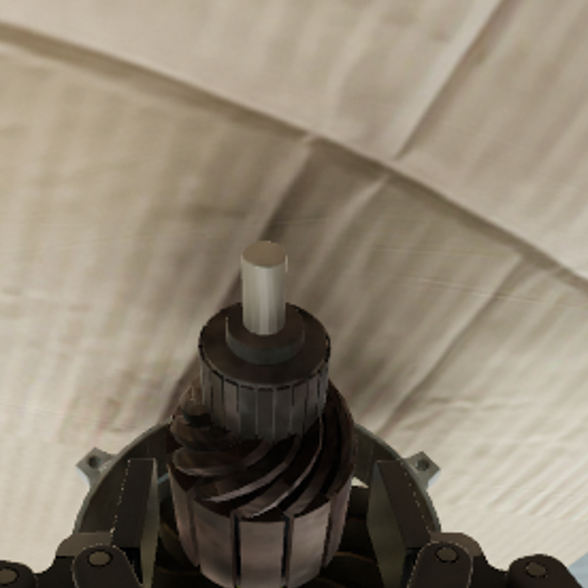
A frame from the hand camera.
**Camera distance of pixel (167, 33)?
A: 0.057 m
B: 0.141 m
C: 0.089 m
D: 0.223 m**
B

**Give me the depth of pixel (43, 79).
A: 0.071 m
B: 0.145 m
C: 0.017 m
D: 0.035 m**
B

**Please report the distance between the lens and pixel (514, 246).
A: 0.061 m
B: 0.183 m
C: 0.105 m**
B

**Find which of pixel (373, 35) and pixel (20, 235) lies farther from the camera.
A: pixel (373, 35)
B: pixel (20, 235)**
B

